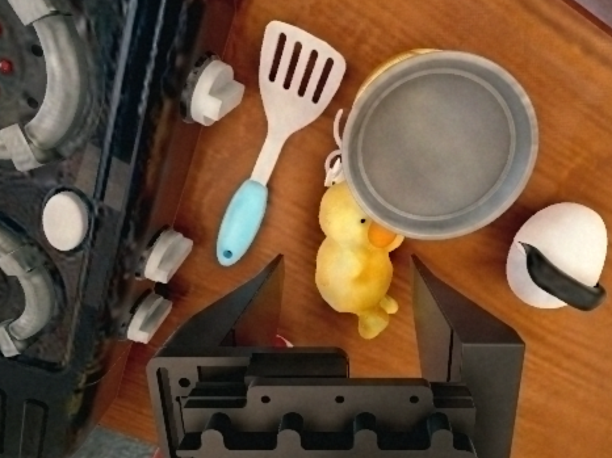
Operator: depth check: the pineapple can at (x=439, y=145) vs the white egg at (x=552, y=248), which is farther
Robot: The white egg is further away.
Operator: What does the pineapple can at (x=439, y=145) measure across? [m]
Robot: Probably around 0.065 m.
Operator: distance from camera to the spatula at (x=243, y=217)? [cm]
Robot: 18.6 cm or so.
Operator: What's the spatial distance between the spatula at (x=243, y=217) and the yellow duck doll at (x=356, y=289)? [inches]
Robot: 2.8 in
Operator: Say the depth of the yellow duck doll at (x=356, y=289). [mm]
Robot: The depth is 167 mm.
